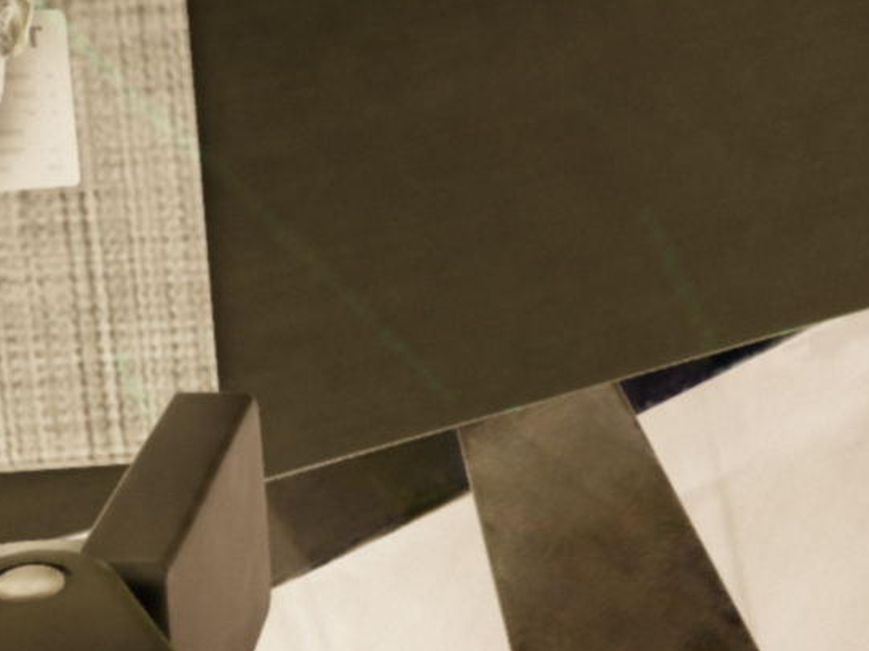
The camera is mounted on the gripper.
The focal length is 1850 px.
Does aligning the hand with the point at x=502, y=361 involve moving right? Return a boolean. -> False
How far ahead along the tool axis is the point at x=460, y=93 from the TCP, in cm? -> 32.9 centimetres.
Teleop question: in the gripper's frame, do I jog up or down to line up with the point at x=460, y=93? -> Down.
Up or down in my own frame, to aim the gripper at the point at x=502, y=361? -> Down.
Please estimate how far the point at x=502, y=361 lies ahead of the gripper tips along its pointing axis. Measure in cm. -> 32.7 centimetres.
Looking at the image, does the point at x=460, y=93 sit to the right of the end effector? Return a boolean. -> False
